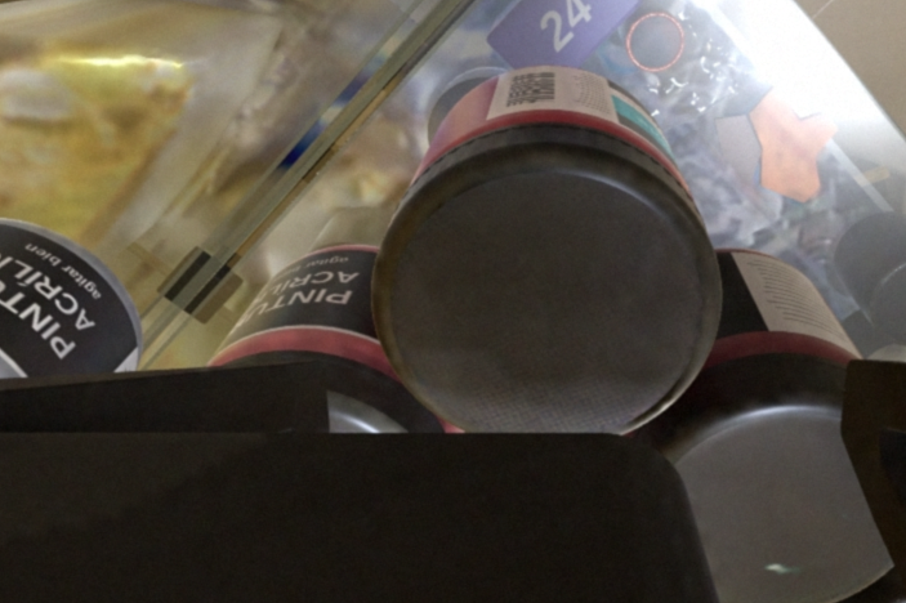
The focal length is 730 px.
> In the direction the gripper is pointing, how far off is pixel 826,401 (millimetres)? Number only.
22
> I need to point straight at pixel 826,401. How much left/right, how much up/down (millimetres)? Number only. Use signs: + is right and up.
[51, -12]
